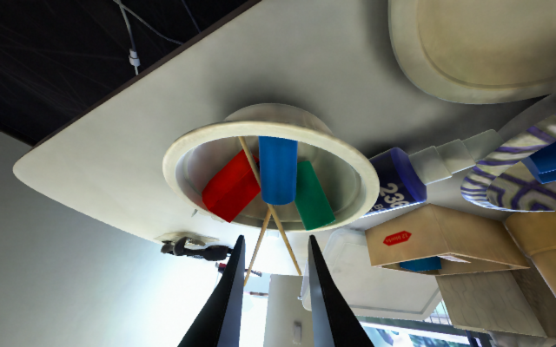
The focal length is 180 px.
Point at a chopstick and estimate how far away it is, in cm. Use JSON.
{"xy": [272, 211], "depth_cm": 17.5}
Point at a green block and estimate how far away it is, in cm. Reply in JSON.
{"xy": [316, 207], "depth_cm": 15.4}
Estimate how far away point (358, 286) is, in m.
0.384
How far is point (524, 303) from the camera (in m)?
0.228
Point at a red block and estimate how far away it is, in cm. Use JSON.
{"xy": [241, 180], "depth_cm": 15.2}
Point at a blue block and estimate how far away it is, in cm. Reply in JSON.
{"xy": [271, 162], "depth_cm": 12.8}
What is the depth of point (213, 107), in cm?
14.6
